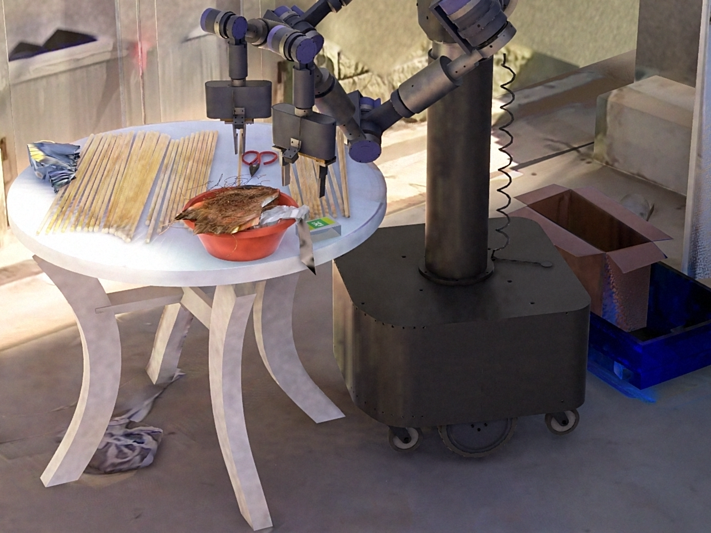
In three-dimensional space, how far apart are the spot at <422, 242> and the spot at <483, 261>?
Roughly 25 cm
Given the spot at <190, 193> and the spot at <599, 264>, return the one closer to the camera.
The spot at <190, 193>
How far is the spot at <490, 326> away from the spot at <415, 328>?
Roughly 19 cm
